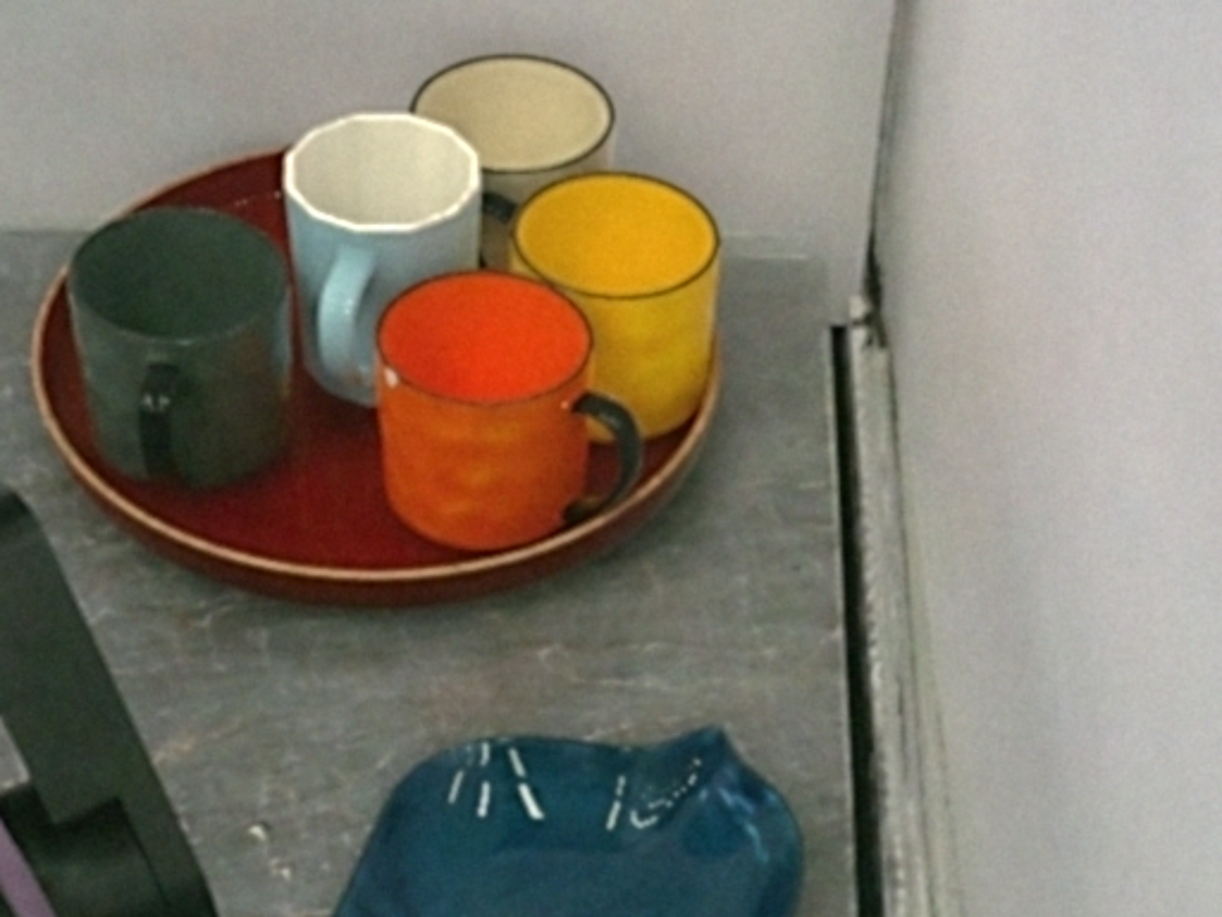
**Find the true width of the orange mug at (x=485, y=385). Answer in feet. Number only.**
0.3

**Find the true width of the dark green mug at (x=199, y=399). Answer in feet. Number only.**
0.3

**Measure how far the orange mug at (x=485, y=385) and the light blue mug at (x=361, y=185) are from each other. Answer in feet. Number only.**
0.3

